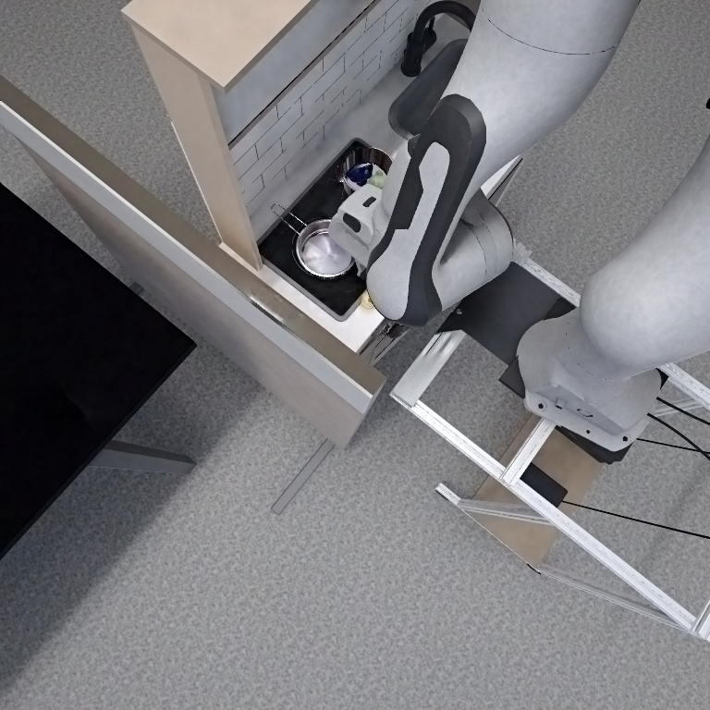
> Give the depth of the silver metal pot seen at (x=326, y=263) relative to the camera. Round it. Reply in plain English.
About 0.85 m.
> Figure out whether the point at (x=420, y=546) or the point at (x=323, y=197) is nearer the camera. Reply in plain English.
The point at (x=323, y=197) is the nearer one.
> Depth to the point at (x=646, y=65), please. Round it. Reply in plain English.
Its depth is about 1.82 m.
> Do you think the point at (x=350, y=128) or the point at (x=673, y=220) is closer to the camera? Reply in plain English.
That's the point at (x=673, y=220).
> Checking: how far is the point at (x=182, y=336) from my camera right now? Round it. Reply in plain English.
0.82 m or so.
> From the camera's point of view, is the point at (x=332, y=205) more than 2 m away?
no
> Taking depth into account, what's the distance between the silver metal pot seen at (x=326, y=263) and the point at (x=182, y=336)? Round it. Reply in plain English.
Somewhere around 0.25 m.
